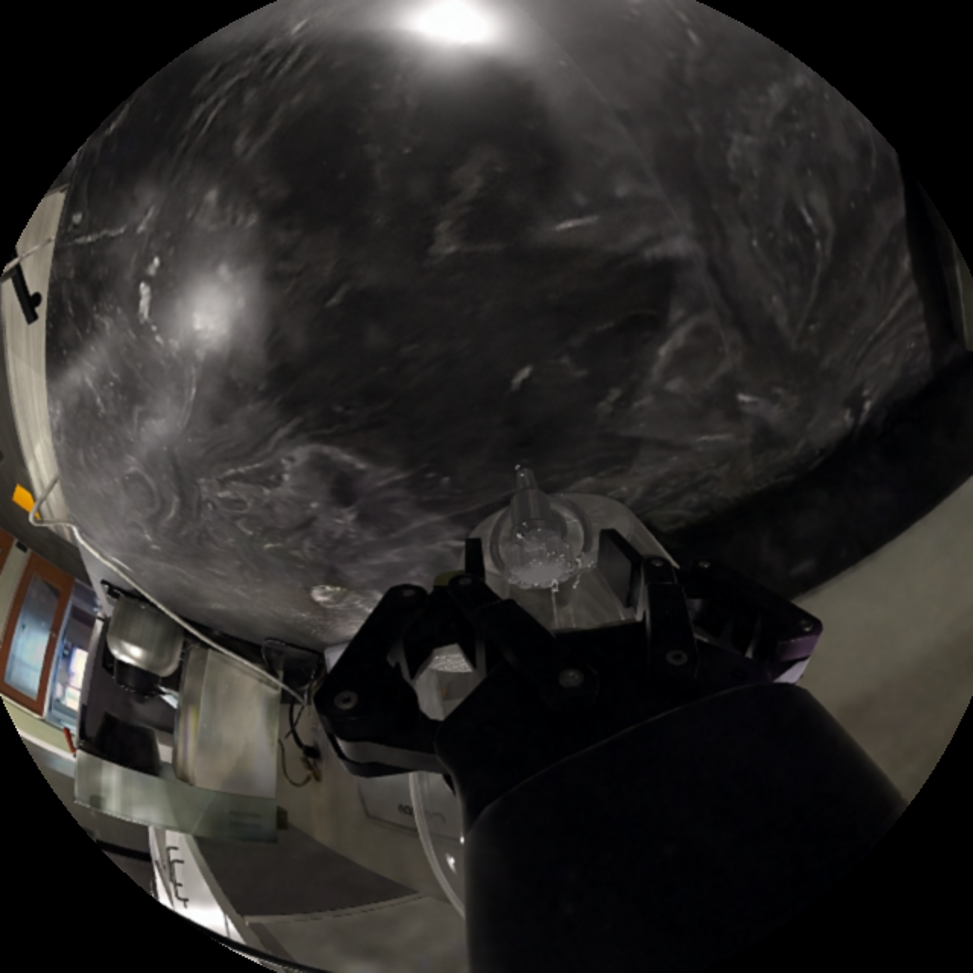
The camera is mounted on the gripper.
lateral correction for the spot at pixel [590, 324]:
right 2.7 cm
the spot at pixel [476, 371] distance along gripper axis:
3.6 cm
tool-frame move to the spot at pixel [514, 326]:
left 1.1 cm / up 10.5 cm / forward 2.1 cm
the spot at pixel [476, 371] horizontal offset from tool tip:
left 2.8 cm
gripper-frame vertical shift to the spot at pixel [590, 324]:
up 10.7 cm
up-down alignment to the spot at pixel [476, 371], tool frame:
up 8.3 cm
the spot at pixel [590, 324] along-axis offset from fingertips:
2.0 cm
